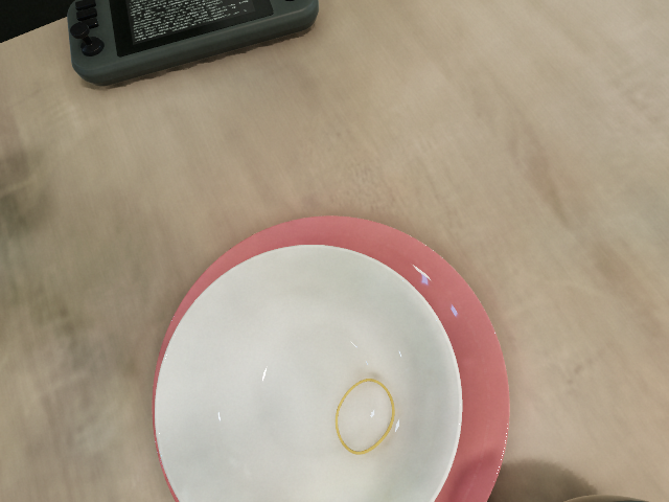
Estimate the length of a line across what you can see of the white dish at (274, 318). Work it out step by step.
True size: about 16.4 cm
Edges: (159, 373), (458, 373)
Apparent size = 458 - 159 = 299 px
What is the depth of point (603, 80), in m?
0.330
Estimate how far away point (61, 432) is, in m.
0.263
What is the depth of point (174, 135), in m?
0.337
